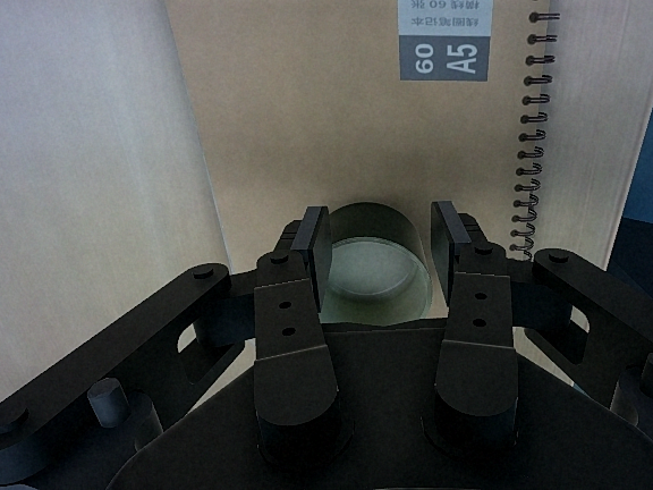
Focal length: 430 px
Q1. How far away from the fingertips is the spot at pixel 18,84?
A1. The gap is 17.3 centimeters.

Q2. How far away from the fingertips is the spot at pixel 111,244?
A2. The gap is 15.6 centimeters.

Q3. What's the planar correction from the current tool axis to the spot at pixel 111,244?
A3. Move 13.8 centimeters to the left and 3.3 centimeters down.

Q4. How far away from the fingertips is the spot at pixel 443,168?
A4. The gap is 6.0 centimeters.

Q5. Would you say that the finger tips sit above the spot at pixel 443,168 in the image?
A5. No.

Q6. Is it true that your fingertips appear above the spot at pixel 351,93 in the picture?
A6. No.

